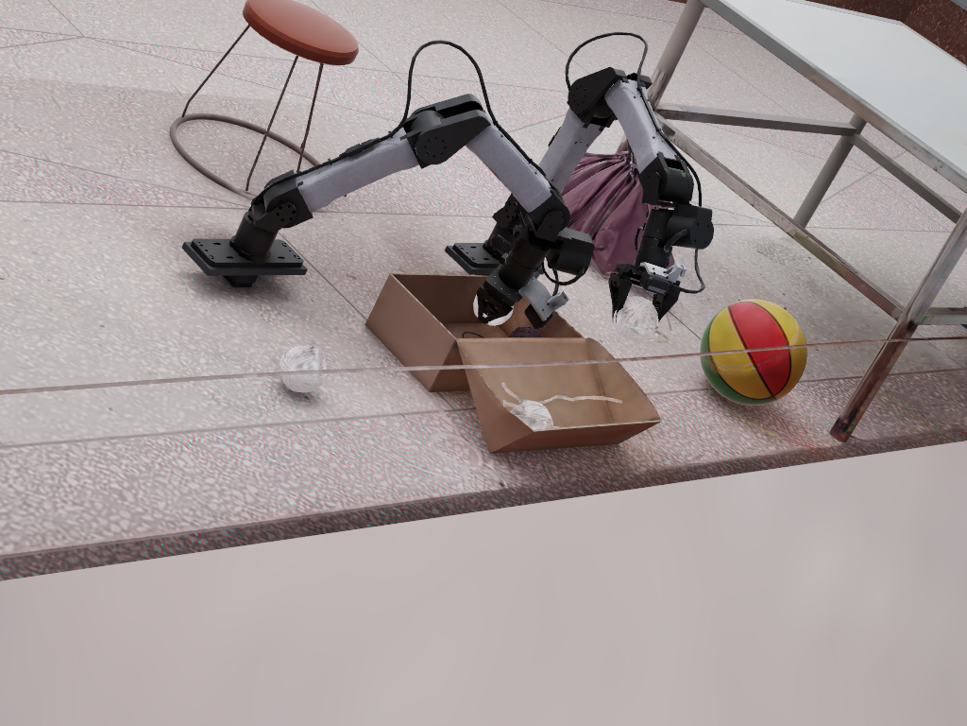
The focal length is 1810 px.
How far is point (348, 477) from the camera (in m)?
2.650
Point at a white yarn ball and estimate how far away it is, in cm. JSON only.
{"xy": [638, 308], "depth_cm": 307.8}
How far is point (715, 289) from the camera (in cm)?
397.6
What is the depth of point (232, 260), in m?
2.939
